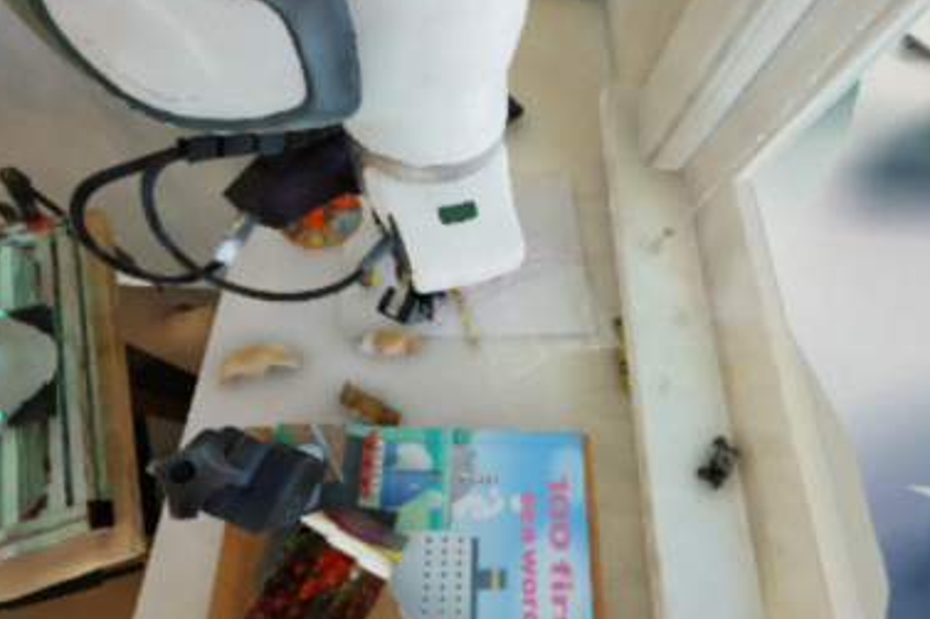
the black clamp at pixel (225, 489) width estimate: 2.0 inches
the tan rounded block at pixel (238, 358) to the black clamp at pixel (225, 489) straight line: 6.9 inches
the black clamp at pixel (225, 489) distance from viewpoint: 8.5 inches
